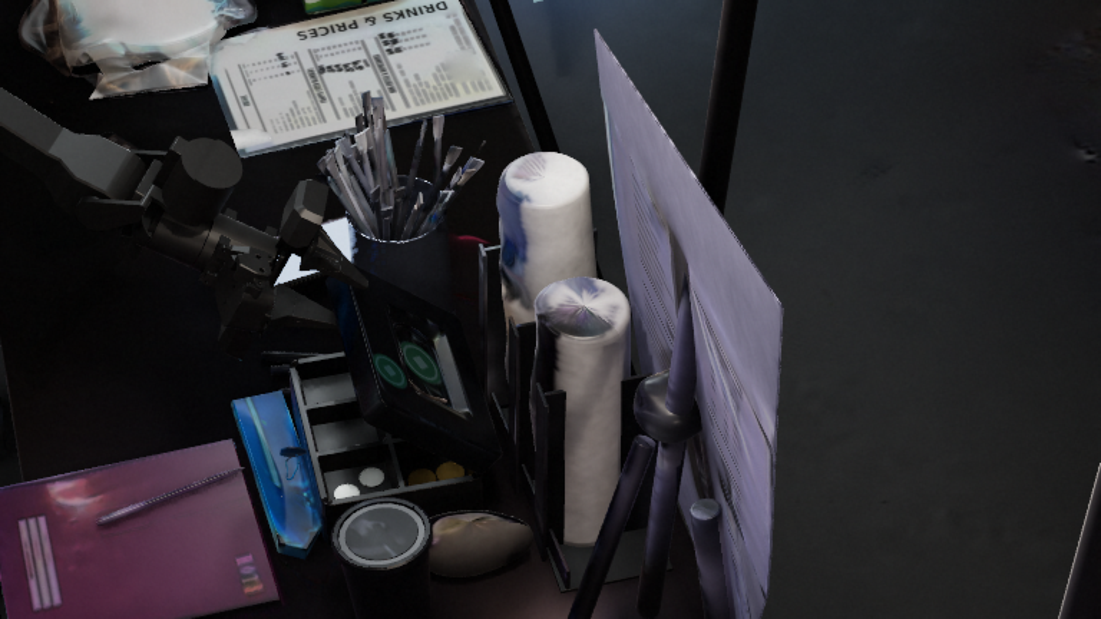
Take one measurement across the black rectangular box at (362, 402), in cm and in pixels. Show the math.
Actual size ≈ 18.3 cm
Edge pixels: (295, 422), (475, 369)
Size in the image = sqrt((475 - 295)^2 + (422 - 369)^2) = 188 px
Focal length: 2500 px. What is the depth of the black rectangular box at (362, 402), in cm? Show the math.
Distance = focal length * actual size / size in the image = 2500 * 18.3 / 188 = 243.4 cm
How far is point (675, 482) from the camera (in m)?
2.10
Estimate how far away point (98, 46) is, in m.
2.83
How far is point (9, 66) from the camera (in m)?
2.88
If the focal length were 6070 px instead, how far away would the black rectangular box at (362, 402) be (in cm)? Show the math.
Distance = focal length * actual size / size in the image = 6070 * 18.3 / 188 = 590.9 cm
